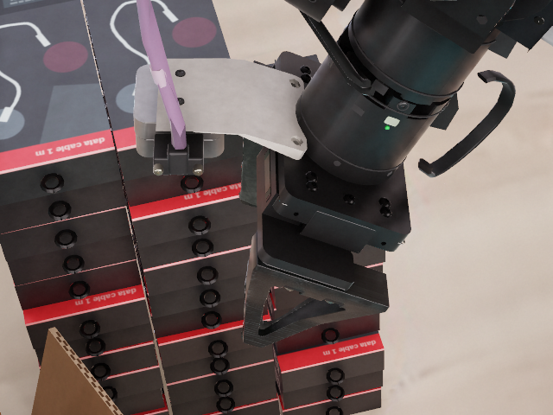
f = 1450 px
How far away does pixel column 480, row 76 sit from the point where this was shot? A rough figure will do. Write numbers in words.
sixty-five centimetres
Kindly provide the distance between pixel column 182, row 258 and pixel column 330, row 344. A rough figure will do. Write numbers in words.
nineteen centimetres
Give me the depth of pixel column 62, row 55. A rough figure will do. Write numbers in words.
eighty-five centimetres
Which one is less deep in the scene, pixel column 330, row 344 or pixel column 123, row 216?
pixel column 123, row 216
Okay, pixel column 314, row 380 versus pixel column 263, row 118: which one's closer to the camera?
pixel column 263, row 118
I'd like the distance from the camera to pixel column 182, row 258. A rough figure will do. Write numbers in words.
eighty-nine centimetres
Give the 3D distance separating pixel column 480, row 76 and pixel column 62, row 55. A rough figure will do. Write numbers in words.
thirty centimetres
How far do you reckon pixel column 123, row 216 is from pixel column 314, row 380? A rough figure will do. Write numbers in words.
twenty-six centimetres
